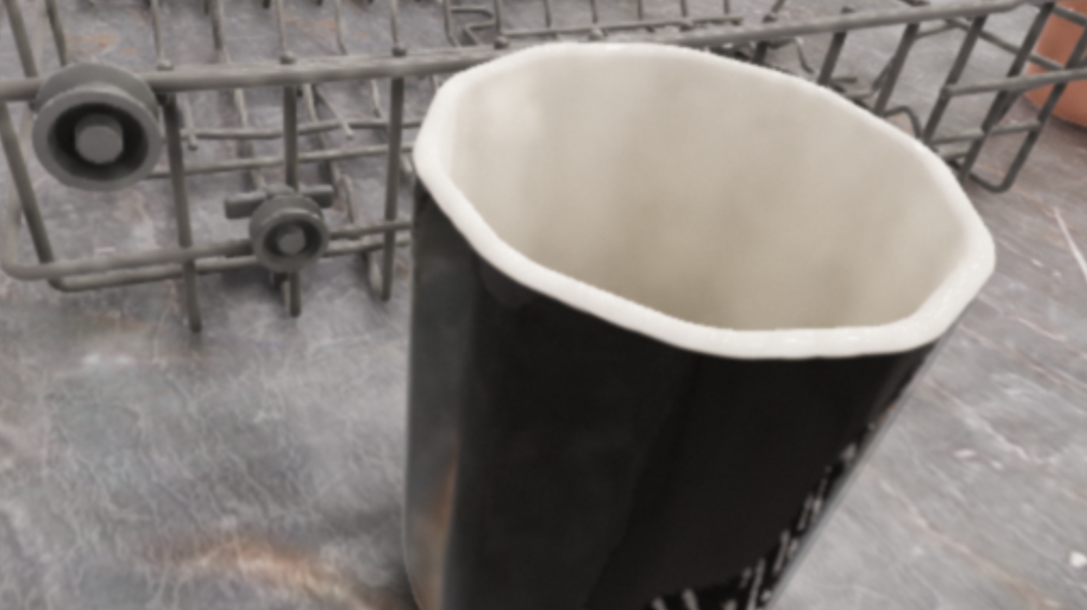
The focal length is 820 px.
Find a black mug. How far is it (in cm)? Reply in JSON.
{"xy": [619, 303], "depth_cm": 9.7}
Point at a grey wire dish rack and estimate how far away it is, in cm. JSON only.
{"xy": [286, 237], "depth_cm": 21.1}
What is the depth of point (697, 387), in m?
0.097
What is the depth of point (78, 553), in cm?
18.9
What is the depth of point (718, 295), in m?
0.181
